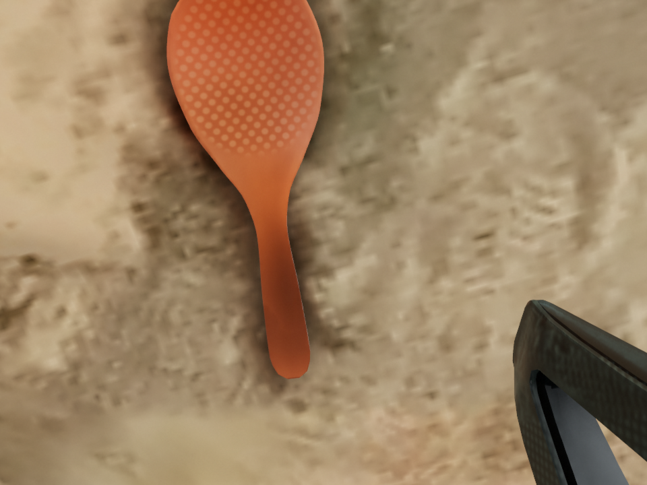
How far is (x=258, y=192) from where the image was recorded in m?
0.300

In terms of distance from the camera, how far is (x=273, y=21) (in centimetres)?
28.3

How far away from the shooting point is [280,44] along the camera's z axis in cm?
28.7

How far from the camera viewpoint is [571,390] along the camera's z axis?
0.088m

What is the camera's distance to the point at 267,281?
30.5 centimetres

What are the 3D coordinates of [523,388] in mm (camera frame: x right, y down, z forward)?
(34, 25, 102)

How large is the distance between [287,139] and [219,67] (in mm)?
50

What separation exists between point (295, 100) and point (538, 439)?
0.751 feet

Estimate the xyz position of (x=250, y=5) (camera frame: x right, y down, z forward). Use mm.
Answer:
(-36, -118, 280)

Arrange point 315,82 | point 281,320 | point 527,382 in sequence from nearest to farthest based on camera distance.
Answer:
point 527,382 < point 315,82 < point 281,320

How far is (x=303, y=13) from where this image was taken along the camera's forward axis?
10.91 inches

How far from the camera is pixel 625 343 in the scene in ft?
0.285

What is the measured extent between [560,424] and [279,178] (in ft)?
0.729

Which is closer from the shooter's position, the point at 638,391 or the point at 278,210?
the point at 638,391

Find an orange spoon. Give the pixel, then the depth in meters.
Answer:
[238, 90], 0.295 meters

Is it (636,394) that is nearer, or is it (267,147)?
(636,394)

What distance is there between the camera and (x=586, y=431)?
9.6 cm
